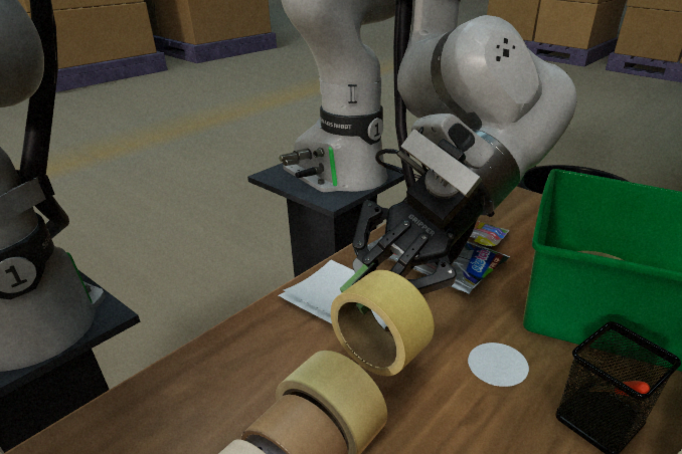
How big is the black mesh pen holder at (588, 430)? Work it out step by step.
Physical span ≈ 12.1 cm
Edge pixels: (580, 435), (640, 335)
Span in the image = sqrt((640 - 580)^2 + (435 - 335)^2) = 117 px
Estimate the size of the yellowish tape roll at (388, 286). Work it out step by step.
Physical span ≈ 9.4 cm
Edge pixels: (350, 286), (415, 356)
Span in the image = sqrt((415 - 350)^2 + (356 - 286)^2) = 96 px
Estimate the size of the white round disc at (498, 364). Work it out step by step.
Physical span ≈ 7.3 cm
Edge pixels: (468, 354), (527, 374)
Span in the image = sqrt((527 - 468)^2 + (374 - 354)^2) = 62 px
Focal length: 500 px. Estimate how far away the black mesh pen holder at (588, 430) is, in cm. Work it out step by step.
Distance = focal length * physical span / span in the image = 500 * 12.1 / 117 = 51.7 cm
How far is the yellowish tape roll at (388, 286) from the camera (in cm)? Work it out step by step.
Distance = focal length * physical span / span in the image = 500 * 9.4 / 96 = 49.0 cm
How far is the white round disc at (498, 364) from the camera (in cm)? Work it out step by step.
Distance = focal length * physical span / span in the image = 500 * 7.3 / 62 = 58.9 cm
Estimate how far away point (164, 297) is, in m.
1.855
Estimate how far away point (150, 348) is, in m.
1.640
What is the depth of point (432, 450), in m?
0.508
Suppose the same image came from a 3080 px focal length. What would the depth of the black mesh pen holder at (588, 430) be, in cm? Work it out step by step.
Distance = focal length * physical span / span in the image = 3080 * 12.1 / 117 = 318.5 cm
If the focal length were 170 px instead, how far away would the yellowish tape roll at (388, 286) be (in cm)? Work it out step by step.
Distance = focal length * physical span / span in the image = 170 * 9.4 / 96 = 16.6 cm
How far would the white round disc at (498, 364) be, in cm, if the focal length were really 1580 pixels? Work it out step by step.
Distance = focal length * physical span / span in the image = 1580 * 7.3 / 62 = 186.0 cm
